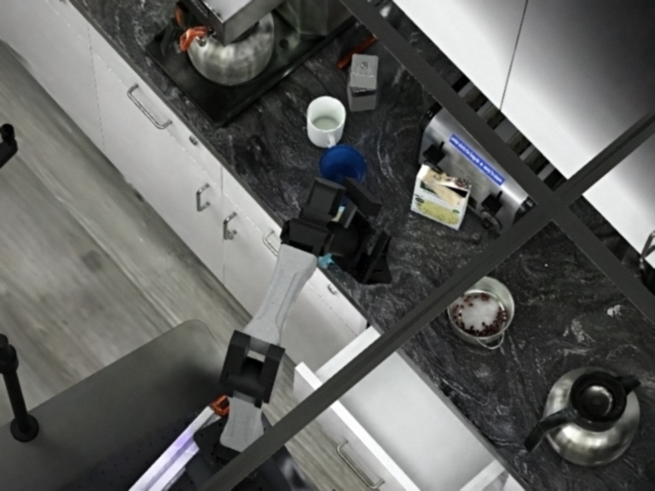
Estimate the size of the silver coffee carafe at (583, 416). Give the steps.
Actual size ≈ 17.8 cm
Edge pixels: (573, 463), (595, 366)
Size in the image = √((595 − 573)² + (463 − 366)²) = 99 px
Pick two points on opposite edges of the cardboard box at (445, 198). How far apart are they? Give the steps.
Actual size ≈ 10.1 cm
Edge pixels: (414, 187), (466, 206)
Size in the image = √((466 − 414)² + (206 − 187)²) = 55 px
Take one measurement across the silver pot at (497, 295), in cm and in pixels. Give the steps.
Actual size ≈ 12.0 cm
Edge pixels: (460, 337), (511, 294)
Size in the image = √((511 − 460)² + (337 − 294)²) = 67 px
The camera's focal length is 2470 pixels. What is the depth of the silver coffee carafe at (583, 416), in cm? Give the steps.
Depth = focal length × actual size / size in the image = 2470 × 17.8 / 99 = 444.1 cm
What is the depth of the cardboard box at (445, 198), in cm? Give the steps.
Depth = focal length × actual size / size in the image = 2470 × 10.1 / 55 = 453.6 cm
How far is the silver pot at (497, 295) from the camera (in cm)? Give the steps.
Depth = focal length × actual size / size in the image = 2470 × 12.0 / 67 = 442.4 cm
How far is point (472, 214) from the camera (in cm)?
456.3
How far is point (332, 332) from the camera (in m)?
4.83
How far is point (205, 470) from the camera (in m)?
4.44
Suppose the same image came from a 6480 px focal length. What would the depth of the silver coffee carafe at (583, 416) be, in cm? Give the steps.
Depth = focal length × actual size / size in the image = 6480 × 17.8 / 99 = 1165.1 cm
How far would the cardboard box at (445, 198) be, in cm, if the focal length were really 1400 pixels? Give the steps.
Depth = focal length × actual size / size in the image = 1400 × 10.1 / 55 = 257.1 cm
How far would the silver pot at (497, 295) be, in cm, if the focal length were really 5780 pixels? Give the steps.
Depth = focal length × actual size / size in the image = 5780 × 12.0 / 67 = 1035.2 cm
